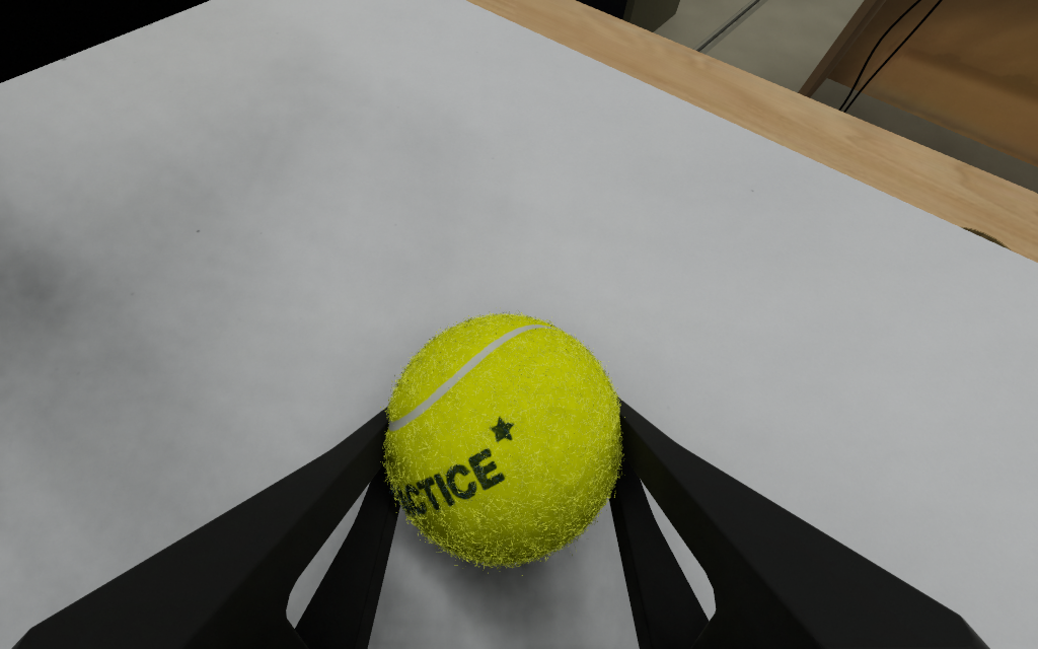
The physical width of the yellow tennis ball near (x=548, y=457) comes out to 5.7 cm.
